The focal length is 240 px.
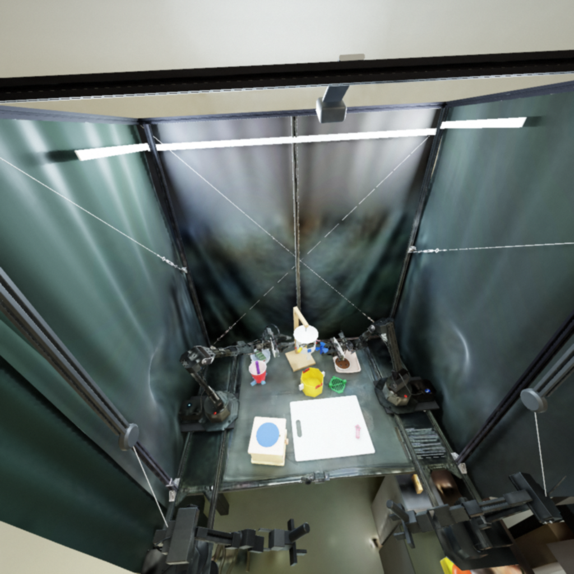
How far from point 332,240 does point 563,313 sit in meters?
0.838

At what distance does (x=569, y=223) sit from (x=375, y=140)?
2.330 ft

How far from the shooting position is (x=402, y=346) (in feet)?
4.909

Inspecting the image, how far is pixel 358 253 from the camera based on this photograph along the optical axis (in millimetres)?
1277

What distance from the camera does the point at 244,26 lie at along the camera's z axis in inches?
51.26

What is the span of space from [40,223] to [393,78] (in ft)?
2.338

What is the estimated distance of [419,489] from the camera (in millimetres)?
998

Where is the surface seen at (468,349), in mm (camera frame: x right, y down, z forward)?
(738, 254, 959)

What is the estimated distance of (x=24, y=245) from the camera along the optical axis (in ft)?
1.555

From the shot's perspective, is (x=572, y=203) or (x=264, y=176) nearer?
(x=572, y=203)

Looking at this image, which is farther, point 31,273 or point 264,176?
point 264,176

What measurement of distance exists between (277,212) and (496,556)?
148.8 cm

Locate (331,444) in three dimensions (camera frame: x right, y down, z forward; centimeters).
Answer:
(20.4, 72.9, 109.3)

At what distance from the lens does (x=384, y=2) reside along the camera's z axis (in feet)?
4.218

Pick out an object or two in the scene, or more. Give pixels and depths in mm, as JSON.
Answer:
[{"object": "white cutting board", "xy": [326, 428], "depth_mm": 1151}, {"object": "blue disc", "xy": [272, 433], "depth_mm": 1046}, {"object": "yellow octagonal container", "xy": [310, 380], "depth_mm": 1376}, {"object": "wooden box", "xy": [275, 455], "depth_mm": 980}, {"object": "hanging apparatus", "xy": [304, 357], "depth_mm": 1504}]

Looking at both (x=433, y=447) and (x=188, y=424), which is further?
(x=188, y=424)

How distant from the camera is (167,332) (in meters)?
1.069

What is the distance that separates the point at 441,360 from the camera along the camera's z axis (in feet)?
3.858
